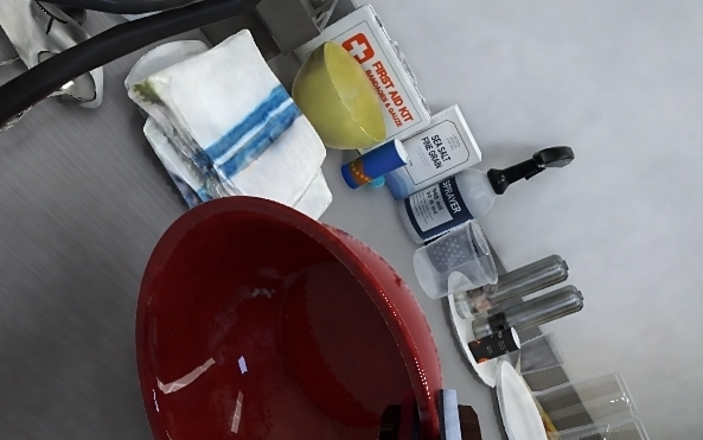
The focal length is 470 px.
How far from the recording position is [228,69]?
42.4 cm

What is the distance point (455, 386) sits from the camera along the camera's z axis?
73.2 centimetres

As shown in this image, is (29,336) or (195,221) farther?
(29,336)

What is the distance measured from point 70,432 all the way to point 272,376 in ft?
0.330

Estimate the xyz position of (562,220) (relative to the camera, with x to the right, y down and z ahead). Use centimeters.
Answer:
(43.2, -0.1, 89.0)

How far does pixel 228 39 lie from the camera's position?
0.440m

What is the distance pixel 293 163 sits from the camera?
45.5 cm

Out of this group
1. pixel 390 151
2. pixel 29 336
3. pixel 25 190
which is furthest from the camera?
pixel 390 151

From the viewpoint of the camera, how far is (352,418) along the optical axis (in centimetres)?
25.1

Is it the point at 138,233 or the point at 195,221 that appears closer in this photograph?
the point at 195,221

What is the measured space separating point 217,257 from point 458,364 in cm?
62.5

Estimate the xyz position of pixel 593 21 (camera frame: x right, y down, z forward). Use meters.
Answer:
(0.397, -0.325, 0.689)

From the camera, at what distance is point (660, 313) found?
96.8cm

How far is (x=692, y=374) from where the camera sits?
104.6 cm

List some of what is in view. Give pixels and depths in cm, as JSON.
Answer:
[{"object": "spray bottle", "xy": [430, 210], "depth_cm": 78.6}, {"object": "yellow bowl", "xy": [351, 125], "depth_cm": 58.9}, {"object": "folded blue striped towels", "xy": [217, 114], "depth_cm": 40.5}, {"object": "white plate", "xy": [528, 433], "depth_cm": 94.4}]

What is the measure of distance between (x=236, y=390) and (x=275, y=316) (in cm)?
4.3

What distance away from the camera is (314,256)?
24.6 cm

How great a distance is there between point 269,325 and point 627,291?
3.107 ft
